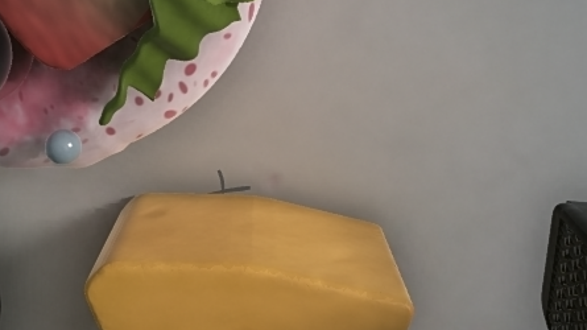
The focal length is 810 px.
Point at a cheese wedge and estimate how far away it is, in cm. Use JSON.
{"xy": [264, 284], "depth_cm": 11.3}
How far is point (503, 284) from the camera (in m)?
0.148
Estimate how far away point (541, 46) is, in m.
0.140
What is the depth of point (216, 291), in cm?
11.3
